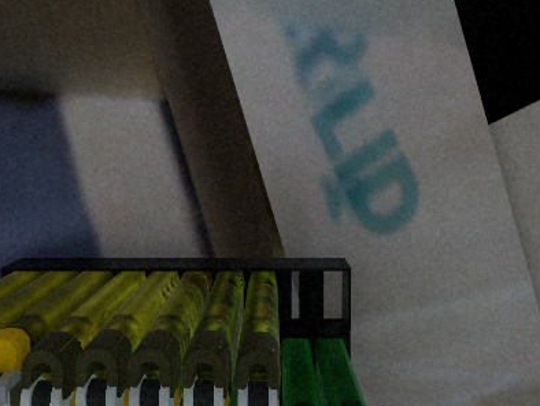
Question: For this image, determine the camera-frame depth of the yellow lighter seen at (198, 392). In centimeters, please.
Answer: 11.7 cm

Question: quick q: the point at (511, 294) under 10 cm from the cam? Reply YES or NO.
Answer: NO

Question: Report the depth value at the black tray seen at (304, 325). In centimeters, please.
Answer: 18.9 cm

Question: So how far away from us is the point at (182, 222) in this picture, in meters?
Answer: 0.191 m

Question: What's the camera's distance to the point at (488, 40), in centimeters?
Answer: 28.7 cm

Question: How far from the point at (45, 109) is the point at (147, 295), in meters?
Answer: 0.086 m

